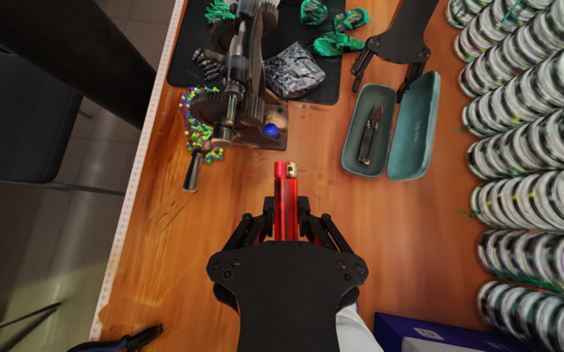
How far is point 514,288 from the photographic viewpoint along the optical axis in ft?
0.83

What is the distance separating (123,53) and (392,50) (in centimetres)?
42.2

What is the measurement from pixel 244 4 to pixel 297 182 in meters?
0.16

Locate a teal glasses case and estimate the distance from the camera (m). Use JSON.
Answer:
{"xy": [403, 165], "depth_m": 0.288}

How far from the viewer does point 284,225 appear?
173 millimetres

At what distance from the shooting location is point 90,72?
30.1 cm

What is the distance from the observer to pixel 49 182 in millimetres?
631

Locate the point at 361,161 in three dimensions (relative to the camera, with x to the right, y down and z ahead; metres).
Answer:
(0.122, -0.023, 0.308)

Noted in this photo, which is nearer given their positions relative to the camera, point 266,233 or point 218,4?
point 266,233

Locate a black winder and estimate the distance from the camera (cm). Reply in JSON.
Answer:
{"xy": [270, 114], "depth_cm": 32.8}

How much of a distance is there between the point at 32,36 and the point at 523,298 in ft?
2.17

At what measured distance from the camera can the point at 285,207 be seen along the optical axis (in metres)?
0.17

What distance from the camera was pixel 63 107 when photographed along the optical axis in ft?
2.11

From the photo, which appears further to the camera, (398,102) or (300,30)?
(300,30)

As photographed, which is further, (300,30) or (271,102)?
(300,30)

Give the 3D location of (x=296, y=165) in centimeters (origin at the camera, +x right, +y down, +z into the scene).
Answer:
(1.2, -0.9, 17.7)

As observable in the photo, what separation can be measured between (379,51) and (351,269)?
0.32 m

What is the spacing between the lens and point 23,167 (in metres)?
0.60

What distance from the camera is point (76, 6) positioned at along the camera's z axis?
252mm
